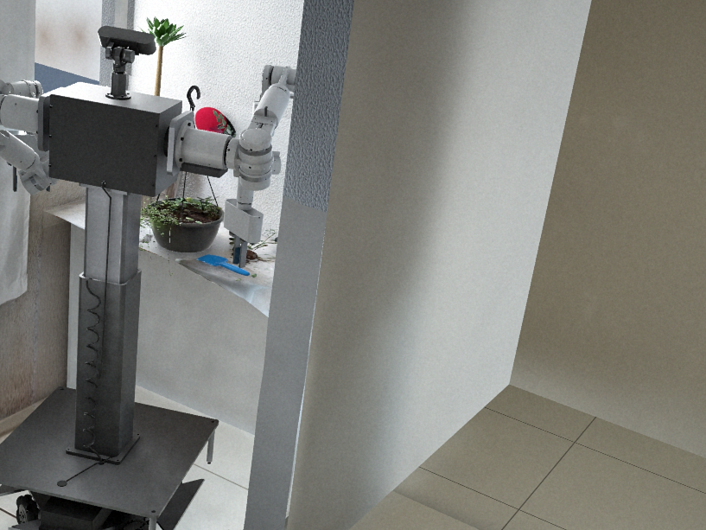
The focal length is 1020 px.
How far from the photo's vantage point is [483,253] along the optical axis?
3748 mm

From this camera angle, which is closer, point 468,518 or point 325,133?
point 325,133

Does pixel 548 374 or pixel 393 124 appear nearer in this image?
pixel 393 124

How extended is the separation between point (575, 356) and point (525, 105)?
1.241 metres

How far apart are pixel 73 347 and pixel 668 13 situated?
2541mm

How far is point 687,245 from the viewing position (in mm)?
3993

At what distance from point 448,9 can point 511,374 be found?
2108mm

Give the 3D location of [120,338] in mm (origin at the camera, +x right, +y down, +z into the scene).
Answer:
(-671, 212, 2956)

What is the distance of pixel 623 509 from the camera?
374.2 cm

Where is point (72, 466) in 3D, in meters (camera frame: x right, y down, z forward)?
(-0.838, 0.601, 3.051)

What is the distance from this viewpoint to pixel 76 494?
292.4cm

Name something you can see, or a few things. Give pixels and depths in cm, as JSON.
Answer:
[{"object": "hanging potted plant", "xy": [187, 236], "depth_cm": 330.3}]

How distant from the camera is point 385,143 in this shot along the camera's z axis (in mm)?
2794

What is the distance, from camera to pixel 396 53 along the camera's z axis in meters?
2.691

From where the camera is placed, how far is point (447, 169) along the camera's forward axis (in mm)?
3217

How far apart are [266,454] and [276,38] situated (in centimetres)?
137.3

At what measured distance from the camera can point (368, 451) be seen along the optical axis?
335.7 centimetres

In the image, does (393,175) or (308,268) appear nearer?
(308,268)
